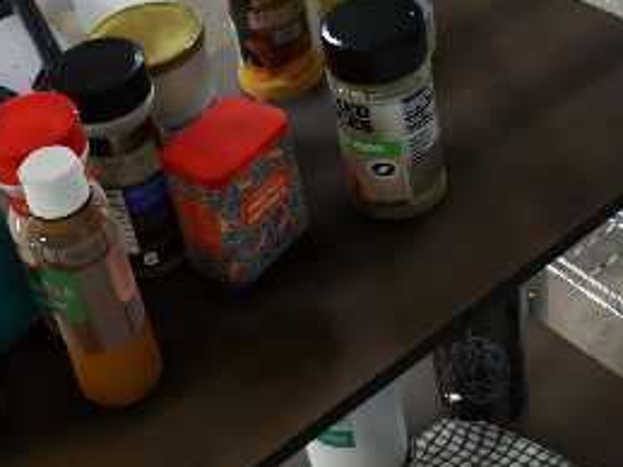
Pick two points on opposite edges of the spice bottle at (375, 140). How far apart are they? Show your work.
True span ≈ 5.2 cm
Edges: (341, 146), (437, 131)
Apparent span = √((437 − 341)² + (146 − 131)²) = 97 px
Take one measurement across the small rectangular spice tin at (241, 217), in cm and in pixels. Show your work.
True span ≈ 6.9 cm
Edges: (182, 234), (302, 200)
Apparent span = √((302 − 182)² + (234 − 200)²) = 125 px
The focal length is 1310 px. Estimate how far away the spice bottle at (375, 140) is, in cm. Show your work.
Depth = focal length × true span ÷ apparent span = 1310 × 5.2 ÷ 97 = 70.2 cm
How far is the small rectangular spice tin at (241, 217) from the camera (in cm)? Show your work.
Depth = focal length × true span ÷ apparent span = 1310 × 6.9 ÷ 125 = 72.3 cm
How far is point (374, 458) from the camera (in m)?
0.97
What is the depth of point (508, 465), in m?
0.98
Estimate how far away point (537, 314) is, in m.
1.32
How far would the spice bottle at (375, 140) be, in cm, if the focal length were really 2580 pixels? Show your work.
Depth = focal length × true span ÷ apparent span = 2580 × 5.2 ÷ 97 = 138.3 cm
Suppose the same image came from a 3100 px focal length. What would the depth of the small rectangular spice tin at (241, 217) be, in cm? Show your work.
Depth = focal length × true span ÷ apparent span = 3100 × 6.9 ÷ 125 = 171.1 cm
